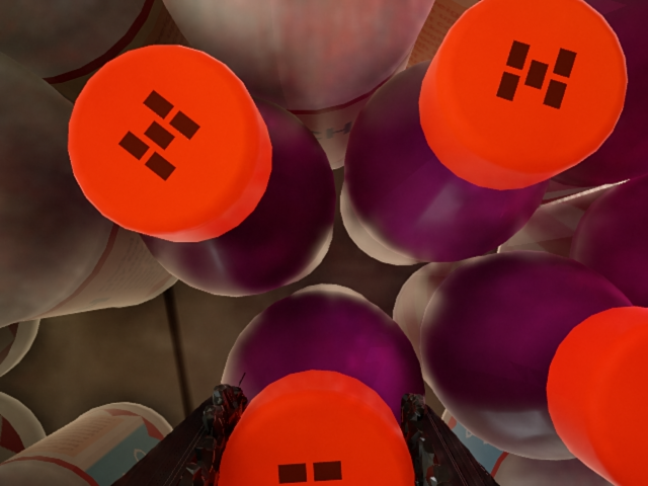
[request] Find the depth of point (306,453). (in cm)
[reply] 7.9 cm.
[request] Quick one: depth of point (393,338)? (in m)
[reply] 0.131 m.
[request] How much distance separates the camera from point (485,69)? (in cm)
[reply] 8.3 cm.
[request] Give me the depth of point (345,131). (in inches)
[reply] 7.1 in.
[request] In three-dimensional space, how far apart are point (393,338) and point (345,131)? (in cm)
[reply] 7.8 cm.
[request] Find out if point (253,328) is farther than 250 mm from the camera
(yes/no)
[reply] No.
